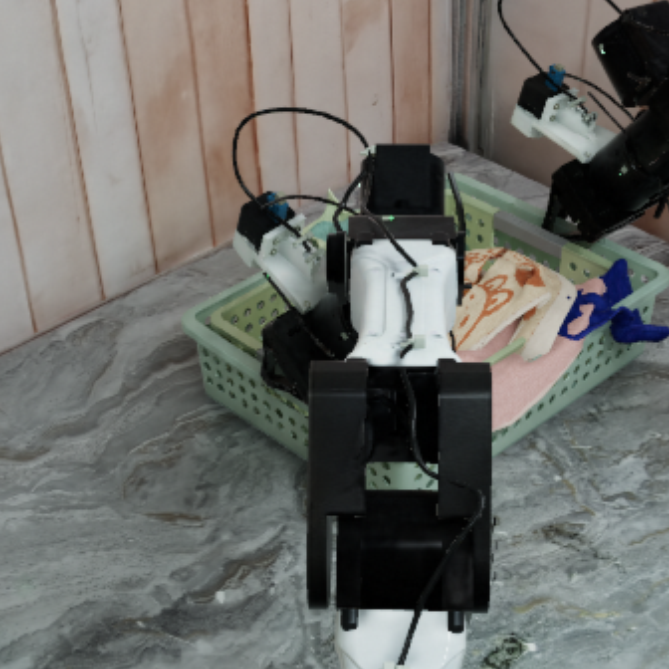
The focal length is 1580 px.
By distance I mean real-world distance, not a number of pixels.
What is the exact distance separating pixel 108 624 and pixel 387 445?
0.40 meters

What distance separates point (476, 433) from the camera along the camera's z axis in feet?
2.54

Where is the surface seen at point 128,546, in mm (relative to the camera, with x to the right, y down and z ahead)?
(-156, 161, 1193)

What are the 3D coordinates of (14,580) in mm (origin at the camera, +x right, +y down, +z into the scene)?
(-237, 183, 1165)

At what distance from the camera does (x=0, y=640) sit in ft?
3.66

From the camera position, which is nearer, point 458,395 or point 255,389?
point 458,395

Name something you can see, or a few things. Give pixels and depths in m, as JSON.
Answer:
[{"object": "blue towel", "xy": [620, 317], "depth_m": 1.269}, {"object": "pink towel", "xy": [514, 399], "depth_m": 1.212}, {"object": "cream towel", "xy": [500, 301], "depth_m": 1.264}]

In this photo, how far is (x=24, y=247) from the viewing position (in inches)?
54.70

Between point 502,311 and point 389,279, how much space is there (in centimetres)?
37.5

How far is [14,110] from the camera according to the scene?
133.0 centimetres

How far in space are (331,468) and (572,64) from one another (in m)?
0.94

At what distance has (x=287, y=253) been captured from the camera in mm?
1141

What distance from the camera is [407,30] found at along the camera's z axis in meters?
1.63

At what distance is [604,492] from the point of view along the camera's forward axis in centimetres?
123.4

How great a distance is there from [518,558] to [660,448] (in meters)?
0.18

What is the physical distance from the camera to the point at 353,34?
1579 millimetres
